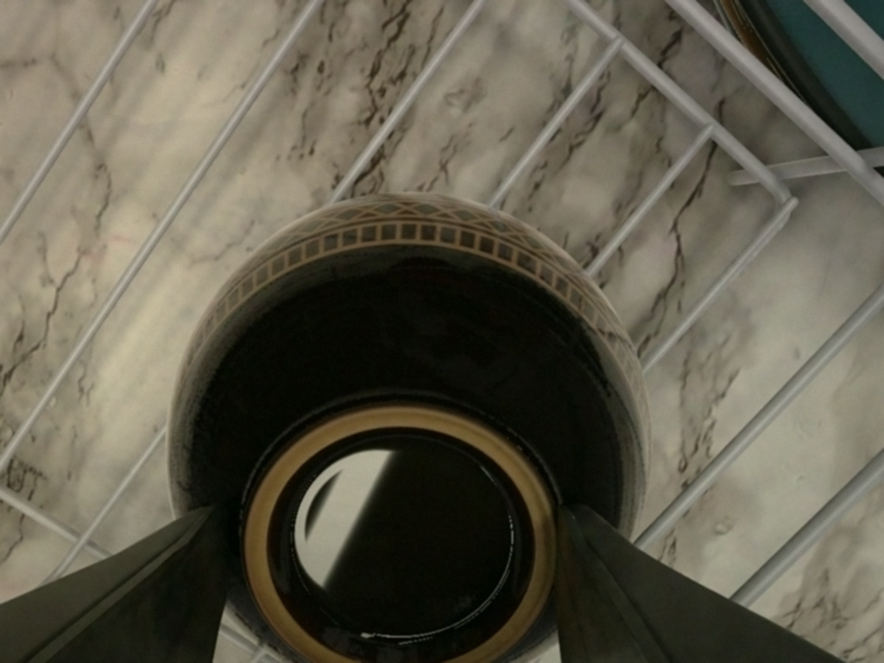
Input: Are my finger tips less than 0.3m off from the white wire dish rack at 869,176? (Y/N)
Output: Y
